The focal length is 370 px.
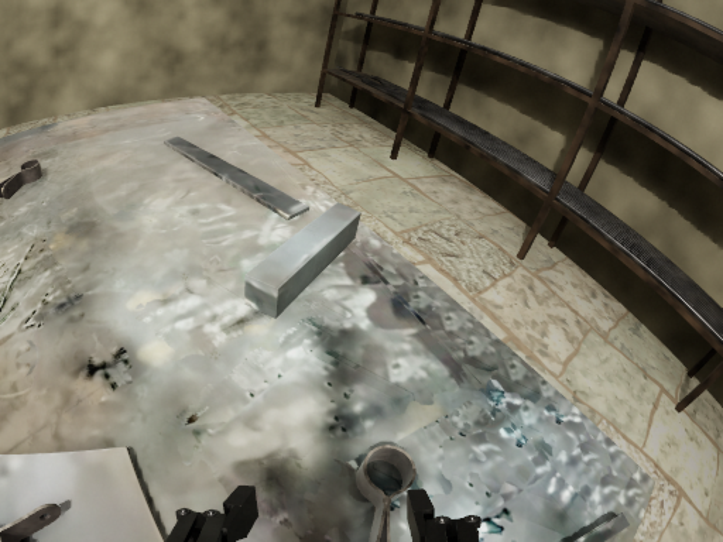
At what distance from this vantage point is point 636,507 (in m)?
0.238

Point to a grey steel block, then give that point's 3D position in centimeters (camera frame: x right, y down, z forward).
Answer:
[274,295], at (-7.6, 2.2, 32.3)

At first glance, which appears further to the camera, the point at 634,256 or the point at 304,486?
the point at 634,256

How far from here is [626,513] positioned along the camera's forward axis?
0.768ft

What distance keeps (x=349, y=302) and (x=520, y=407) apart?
0.200 m

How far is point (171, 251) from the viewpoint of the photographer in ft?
1.242

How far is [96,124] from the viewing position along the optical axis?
0.610 metres

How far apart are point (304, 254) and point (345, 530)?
0.805 feet

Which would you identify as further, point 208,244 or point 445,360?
point 208,244

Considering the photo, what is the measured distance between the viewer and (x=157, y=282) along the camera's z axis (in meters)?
0.340

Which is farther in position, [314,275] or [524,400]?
[314,275]

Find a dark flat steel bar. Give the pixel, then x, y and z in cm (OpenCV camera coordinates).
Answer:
(213, 164), at (-22.9, -16.6, 53.6)

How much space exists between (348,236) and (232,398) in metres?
0.235

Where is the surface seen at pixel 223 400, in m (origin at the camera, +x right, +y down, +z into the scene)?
(-0.107, 0.100, 0.266)

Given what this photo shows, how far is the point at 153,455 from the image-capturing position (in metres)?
0.215

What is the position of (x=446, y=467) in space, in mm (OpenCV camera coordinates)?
(67, 154, 260)

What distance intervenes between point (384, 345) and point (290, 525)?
0.186 metres

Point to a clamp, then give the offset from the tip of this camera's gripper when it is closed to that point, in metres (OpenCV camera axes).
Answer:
[403, 458], offset (0.042, 0.036, 0.111)

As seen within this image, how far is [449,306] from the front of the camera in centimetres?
40.8

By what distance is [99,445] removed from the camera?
206 mm
